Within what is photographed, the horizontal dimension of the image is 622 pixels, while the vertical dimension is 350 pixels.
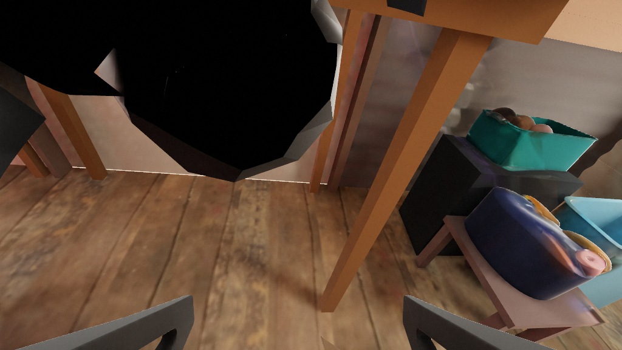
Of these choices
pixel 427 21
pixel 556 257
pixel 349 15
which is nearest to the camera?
pixel 427 21

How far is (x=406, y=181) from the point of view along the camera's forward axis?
43.3 centimetres

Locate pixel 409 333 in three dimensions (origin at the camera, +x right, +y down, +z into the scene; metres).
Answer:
(0.044, 0.070, 0.108)

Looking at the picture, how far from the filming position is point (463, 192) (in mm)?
817

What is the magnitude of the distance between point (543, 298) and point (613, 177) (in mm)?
1193

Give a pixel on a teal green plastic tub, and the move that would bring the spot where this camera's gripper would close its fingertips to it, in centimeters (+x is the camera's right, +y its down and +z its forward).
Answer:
[526,147], offset (69.9, -15.0, 66.3)

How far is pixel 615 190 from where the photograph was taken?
1273mm

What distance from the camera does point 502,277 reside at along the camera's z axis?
703 mm

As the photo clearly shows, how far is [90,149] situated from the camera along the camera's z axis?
1.009m

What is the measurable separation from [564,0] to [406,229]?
1036mm

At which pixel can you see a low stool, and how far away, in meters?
(509, 299), 0.656 meters

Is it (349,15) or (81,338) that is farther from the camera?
(349,15)

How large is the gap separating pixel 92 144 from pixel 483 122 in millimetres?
1542

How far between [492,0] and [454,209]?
75.9 cm

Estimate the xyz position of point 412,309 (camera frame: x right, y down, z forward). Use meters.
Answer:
(0.044, 0.058, 0.104)

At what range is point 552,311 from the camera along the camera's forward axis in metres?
0.649

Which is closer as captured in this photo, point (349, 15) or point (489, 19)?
point (489, 19)

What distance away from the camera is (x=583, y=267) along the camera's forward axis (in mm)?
586

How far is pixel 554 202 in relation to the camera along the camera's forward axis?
88.3 centimetres
